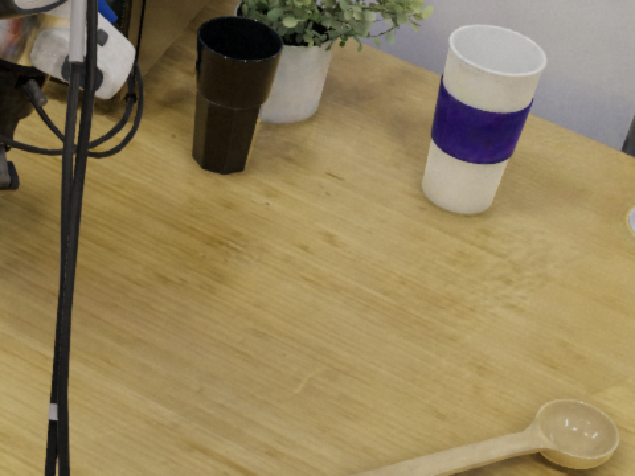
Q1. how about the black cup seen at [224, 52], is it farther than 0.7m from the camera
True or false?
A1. True.

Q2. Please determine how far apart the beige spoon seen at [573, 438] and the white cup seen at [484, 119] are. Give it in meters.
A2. 0.31

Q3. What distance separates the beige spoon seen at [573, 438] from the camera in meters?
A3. 1.23

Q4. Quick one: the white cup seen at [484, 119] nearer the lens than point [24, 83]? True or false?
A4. False.

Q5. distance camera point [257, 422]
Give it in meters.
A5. 1.19

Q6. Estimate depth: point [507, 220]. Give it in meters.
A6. 1.46

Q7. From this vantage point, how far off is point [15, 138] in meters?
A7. 1.43

